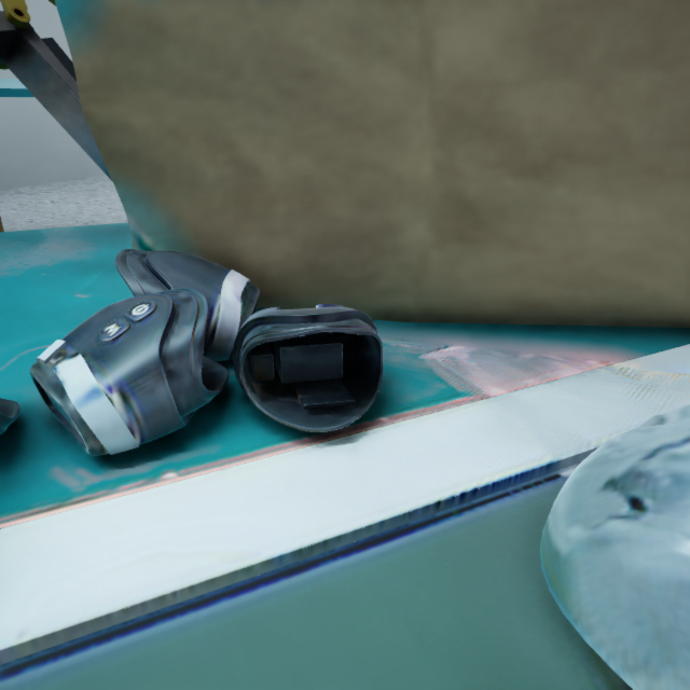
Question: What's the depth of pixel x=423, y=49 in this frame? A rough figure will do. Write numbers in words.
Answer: eighteen centimetres

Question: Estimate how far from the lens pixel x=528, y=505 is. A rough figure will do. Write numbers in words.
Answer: seventeen centimetres

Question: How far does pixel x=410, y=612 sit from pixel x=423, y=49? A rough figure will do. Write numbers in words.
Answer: eighteen centimetres

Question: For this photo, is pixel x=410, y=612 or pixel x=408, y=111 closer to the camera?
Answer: pixel x=410, y=612

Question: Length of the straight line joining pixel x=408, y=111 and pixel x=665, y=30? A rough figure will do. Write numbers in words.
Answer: nine centimetres

